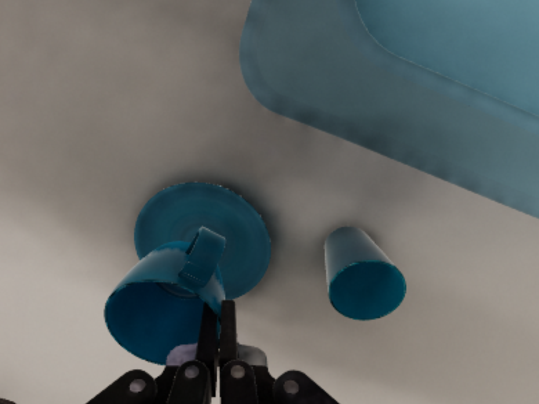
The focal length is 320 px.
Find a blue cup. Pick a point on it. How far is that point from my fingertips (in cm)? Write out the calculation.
Where the fingertips would meet: pixel (220, 314), depth ≈ 15.7 cm
Blue cup: pixel (373, 291), depth ≈ 19.8 cm
Forward = object depth - fingertip depth = 19.8 - 15.7 = 4.1 cm
Right of the fingertips ≈ 9.4 cm
Down from the fingertips ≈ -0.2 cm
Total distance = √(forward² + right² + down²) = √(4.1² + 9.4² + (-0.2)²) = 10.3 cm
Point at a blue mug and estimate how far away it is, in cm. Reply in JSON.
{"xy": [149, 310], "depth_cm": 18.1}
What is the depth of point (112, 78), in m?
0.195
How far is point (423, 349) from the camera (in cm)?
25.6
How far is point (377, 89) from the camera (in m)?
0.093
